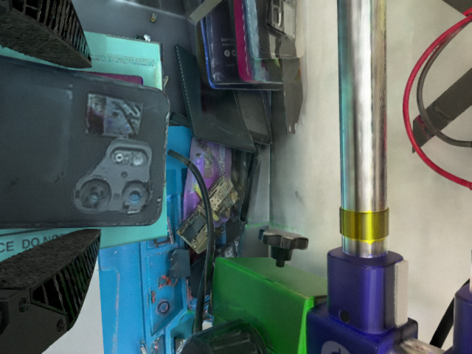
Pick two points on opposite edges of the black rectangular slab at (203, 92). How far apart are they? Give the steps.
Real span ≈ 9.7 cm
Edges: (187, 50), (225, 145)
Span in pixels = √((225 − 187)² + (145 − 50)²) = 102 px
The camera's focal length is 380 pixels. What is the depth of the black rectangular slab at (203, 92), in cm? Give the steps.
Depth = focal length × real span / span in pixels = 380 × 9.7 / 102 = 36.1 cm
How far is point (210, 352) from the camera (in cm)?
22.9
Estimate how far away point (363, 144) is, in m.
0.204
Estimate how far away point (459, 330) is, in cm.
16.5
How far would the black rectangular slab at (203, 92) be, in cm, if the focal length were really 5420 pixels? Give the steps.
Depth = focal length × real span / span in pixels = 5420 × 9.7 / 102 = 515.4 cm
